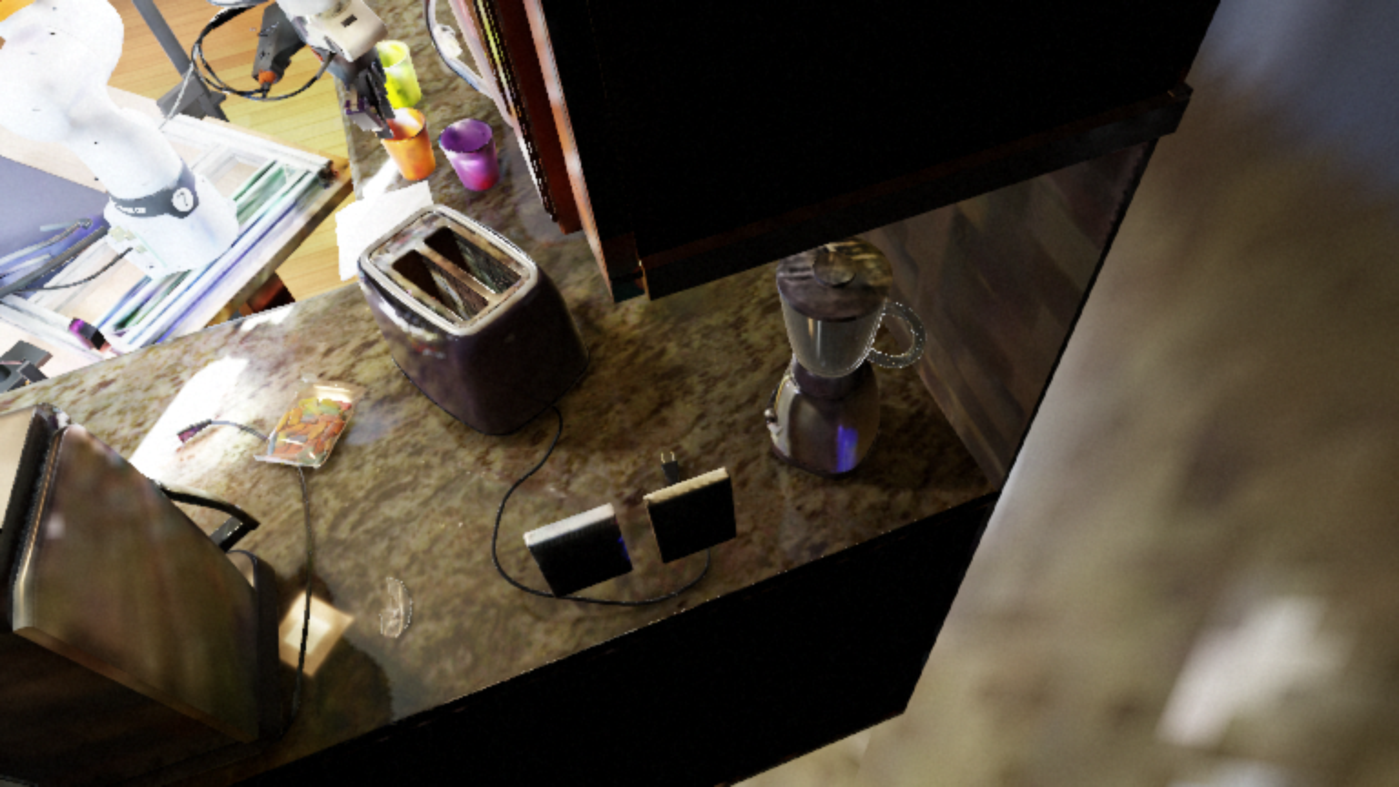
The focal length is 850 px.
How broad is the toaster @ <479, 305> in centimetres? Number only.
28.7

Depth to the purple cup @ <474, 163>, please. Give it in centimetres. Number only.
127.4

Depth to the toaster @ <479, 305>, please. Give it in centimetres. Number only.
99.2

